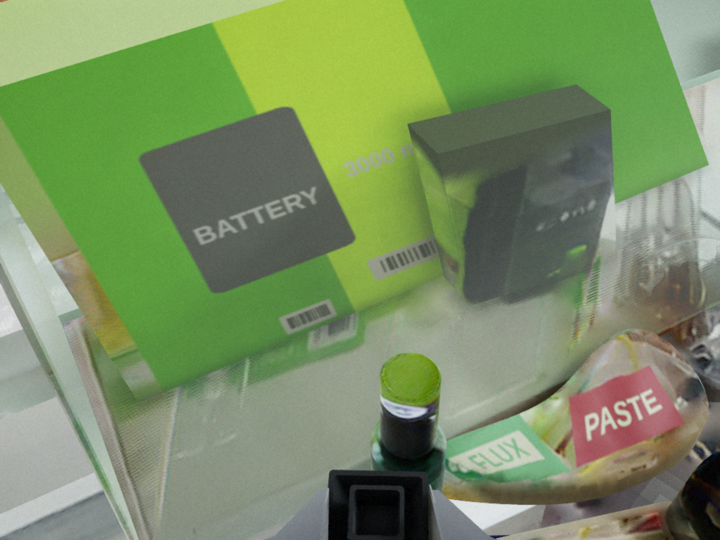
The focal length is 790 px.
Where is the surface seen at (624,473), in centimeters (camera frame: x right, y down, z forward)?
(13.3, 10.2, 39.5)

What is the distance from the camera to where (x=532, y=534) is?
1.128 ft

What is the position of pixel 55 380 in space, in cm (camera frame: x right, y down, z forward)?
(-9.4, 3.4, 24.3)

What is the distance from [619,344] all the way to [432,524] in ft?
1.04

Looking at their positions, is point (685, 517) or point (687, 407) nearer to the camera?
point (685, 517)

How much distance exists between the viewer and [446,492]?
1.311 feet

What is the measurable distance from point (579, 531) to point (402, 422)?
0.11 metres

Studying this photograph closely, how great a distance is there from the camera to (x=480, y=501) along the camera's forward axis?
401 mm

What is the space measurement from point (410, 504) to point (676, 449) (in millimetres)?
304

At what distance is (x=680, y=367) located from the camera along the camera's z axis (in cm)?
42.3

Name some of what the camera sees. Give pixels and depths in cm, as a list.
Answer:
- green bottle [413, 427]: 29.9 cm

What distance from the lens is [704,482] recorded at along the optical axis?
33.9cm

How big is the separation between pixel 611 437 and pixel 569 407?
0.03 m

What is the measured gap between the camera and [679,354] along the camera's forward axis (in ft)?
1.40

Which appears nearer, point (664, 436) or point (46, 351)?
point (46, 351)

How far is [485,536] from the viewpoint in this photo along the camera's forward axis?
0.12 meters

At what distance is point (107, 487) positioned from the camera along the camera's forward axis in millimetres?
288

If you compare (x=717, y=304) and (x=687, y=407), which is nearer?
(x=687, y=407)
